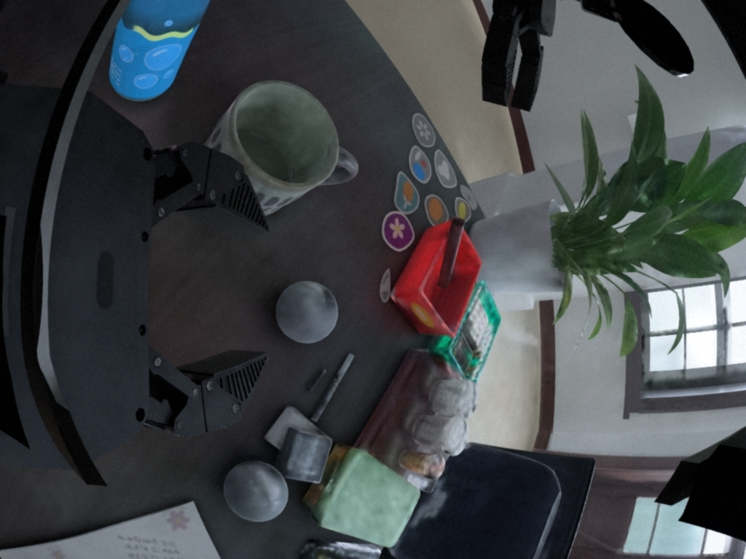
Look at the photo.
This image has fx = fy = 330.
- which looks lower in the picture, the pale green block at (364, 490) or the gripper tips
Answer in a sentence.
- The pale green block at (364, 490) is lower in the picture.
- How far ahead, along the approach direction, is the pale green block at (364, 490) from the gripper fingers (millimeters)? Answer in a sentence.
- Only counting the approach direction, the pale green block at (364, 490) is forward of the fingertip plane by 104 millimeters.
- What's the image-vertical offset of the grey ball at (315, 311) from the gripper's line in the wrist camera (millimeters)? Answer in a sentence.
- From the hand camera's perspective, the grey ball at (315, 311) is offset from the gripper centerline by 14 millimeters down.
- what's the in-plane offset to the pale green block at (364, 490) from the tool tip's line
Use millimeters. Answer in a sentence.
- Before approaching the pale green block at (364, 490), the arm must first move 63 millimeters right and 208 millimeters down.
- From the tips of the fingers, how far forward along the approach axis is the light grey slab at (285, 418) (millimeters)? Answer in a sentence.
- The axial distance from the jaws to the light grey slab at (285, 418) is 80 millimeters.
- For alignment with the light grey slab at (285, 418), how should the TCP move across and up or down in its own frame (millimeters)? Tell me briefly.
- Shift 9 millimeters left and 116 millimeters down.
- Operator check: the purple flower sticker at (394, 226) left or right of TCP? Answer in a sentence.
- The side of the gripper that the purple flower sticker at (394, 226) is on is the right.
